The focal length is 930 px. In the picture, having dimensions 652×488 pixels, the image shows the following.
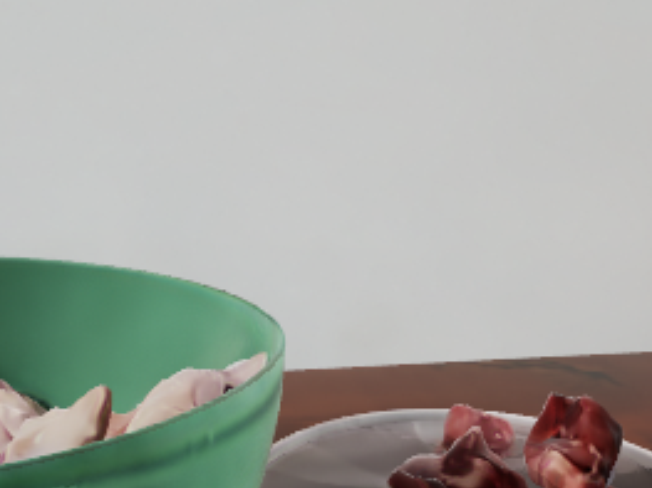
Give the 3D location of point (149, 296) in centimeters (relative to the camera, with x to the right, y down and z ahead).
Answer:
(-9.0, 2.7, 49.0)

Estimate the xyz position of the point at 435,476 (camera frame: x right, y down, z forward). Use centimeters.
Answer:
(5.8, 12.4, 49.0)

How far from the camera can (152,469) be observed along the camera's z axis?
0.286 meters

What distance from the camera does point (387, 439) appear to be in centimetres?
60.8

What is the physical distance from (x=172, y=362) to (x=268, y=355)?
0.287 feet

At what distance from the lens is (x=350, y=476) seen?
1.808 feet

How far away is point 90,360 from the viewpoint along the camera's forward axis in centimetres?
50.4

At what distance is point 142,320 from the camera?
494 mm

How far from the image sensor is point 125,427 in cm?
40.5

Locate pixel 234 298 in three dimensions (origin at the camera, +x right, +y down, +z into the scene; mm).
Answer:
(-43, 26, 452)

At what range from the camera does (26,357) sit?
1.666ft

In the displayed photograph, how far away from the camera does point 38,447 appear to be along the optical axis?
0.337 meters

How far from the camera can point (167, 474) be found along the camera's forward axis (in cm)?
29.1
